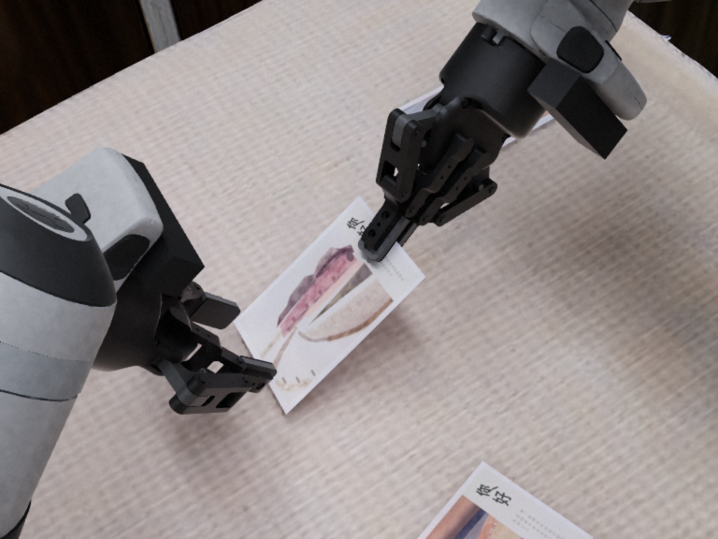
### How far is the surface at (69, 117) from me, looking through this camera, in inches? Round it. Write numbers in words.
Thirty-seven inches.

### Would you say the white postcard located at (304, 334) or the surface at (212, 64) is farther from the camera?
The surface at (212, 64).

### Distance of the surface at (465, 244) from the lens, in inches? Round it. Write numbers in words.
Thirty-two inches.

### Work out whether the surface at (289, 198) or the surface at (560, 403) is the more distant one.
The surface at (289, 198).

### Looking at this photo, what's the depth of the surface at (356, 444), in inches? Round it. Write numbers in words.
Twenty-nine inches.

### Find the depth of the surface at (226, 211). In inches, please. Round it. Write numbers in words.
Thirty-four inches.

